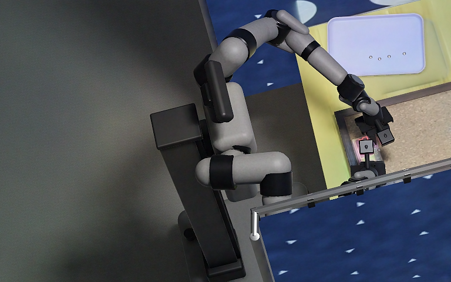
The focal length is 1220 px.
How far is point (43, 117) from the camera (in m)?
4.794
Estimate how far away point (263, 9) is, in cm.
379.4
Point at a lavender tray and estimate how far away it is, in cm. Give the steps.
Pixel: (350, 36)
Opposite edges: (327, 47), (424, 42)
Apparent span = √((424 - 327)² + (47 - 42)²) = 97 px
Real span ≈ 30.8 cm
Depth = focal length × real span / apparent span = 1220 × 30.8 / 97 = 387.4 cm
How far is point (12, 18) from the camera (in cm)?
502.2
